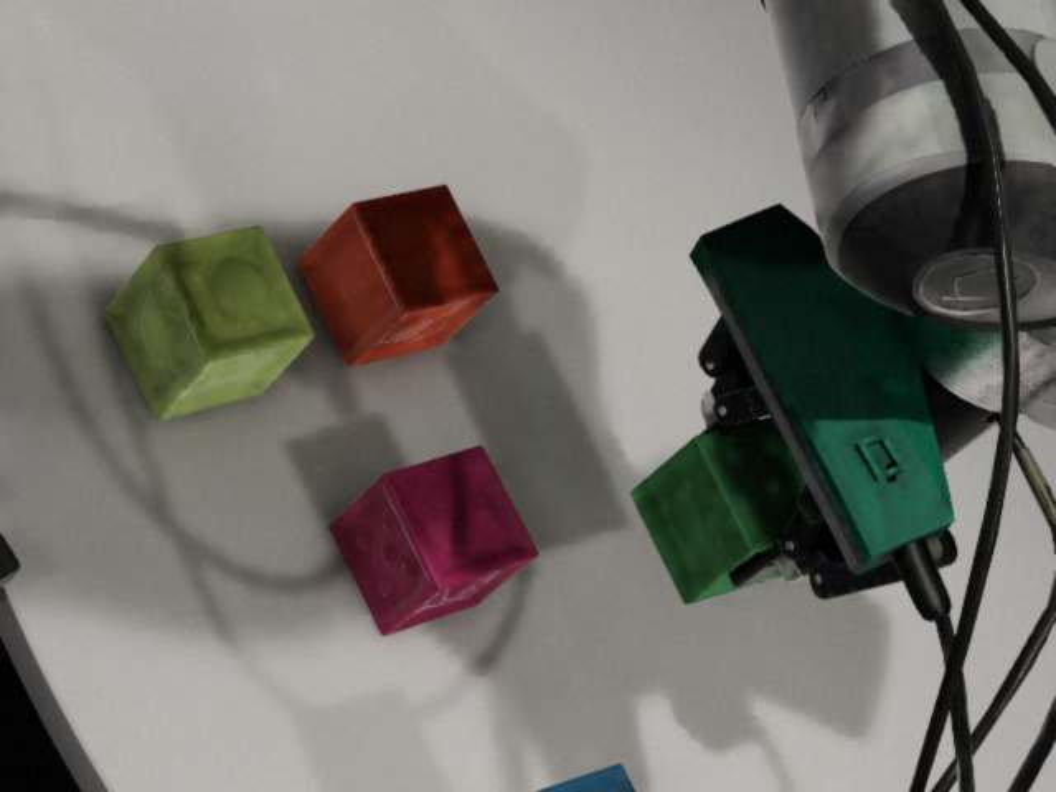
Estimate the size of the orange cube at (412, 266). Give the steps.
Real size ~ 7.3 cm
Endpoints: (321, 310), (473, 237)
Apparent size = sqrt((473 - 321)**2 + (310 - 237)**2) = 169 px
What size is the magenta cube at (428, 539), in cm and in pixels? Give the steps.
Real size ~ 7.3 cm
Endpoints: (353, 578), (509, 499)
Apparent size = sqrt((509 - 353)**2 + (578 - 499)**2) = 175 px
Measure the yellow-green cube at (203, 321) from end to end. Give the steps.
Real size ~ 7.4 cm
Endpoints: (127, 359), (288, 280)
Apparent size = sqrt((288 - 127)**2 + (359 - 280)**2) = 179 px
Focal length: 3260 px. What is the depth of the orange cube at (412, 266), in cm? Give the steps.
Distance = focal length * real size / apparent size = 3260 * 7.3 / 169 = 140.8 cm
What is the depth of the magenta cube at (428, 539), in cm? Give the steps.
Distance = focal length * real size / apparent size = 3260 * 7.3 / 175 = 136.0 cm
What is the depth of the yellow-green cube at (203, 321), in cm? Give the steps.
Distance = focal length * real size / apparent size = 3260 * 7.4 / 179 = 134.8 cm
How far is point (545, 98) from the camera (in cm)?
154.2
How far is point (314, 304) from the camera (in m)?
1.411
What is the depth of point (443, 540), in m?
1.322
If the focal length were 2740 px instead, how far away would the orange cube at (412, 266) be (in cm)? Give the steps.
Distance = focal length * real size / apparent size = 2740 * 7.3 / 169 = 118.4 cm
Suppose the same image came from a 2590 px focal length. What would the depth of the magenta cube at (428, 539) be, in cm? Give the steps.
Distance = focal length * real size / apparent size = 2590 * 7.3 / 175 = 108.0 cm
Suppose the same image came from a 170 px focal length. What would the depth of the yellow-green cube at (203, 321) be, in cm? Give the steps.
Distance = focal length * real size / apparent size = 170 * 7.4 / 179 = 7.0 cm
